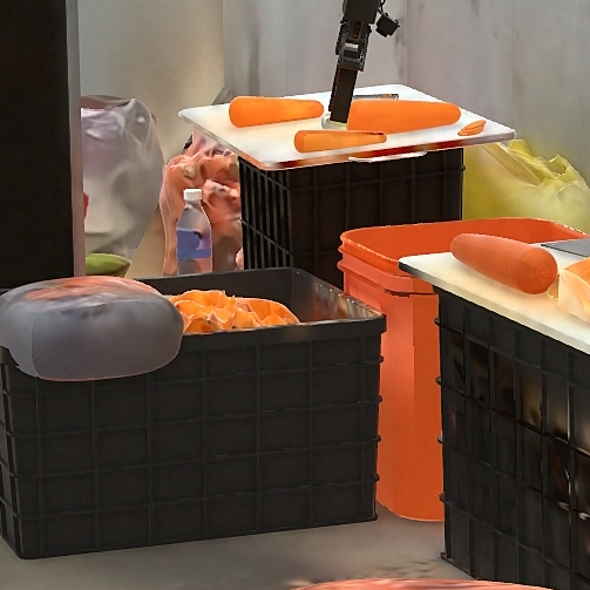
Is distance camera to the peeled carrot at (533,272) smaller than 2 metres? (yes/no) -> No.
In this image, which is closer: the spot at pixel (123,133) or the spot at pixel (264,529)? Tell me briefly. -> Looks like the spot at pixel (264,529).
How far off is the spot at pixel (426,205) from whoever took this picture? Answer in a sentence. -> That's 3.66 metres.
